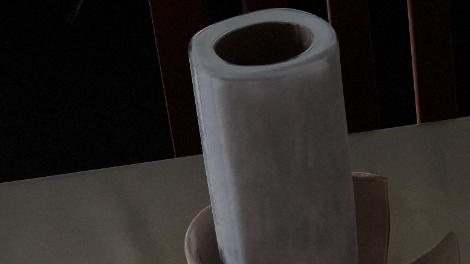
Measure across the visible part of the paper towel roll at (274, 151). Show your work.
Physical size ≈ 7.0 cm
Endpoints: (203, 159), (349, 144)
Size in the image = √((349 − 203)² + (159 − 144)²) = 147 px
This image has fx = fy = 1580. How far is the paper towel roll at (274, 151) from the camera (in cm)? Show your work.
Depth = focal length × physical size / size in the image = 1580 × 7.0 / 147 = 75.2 cm
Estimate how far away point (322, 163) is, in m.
0.743
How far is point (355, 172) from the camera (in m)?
0.837
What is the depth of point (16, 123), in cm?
189.4
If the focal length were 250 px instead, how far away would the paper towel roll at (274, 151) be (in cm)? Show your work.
Depth = focal length × physical size / size in the image = 250 × 7.0 / 147 = 11.9 cm
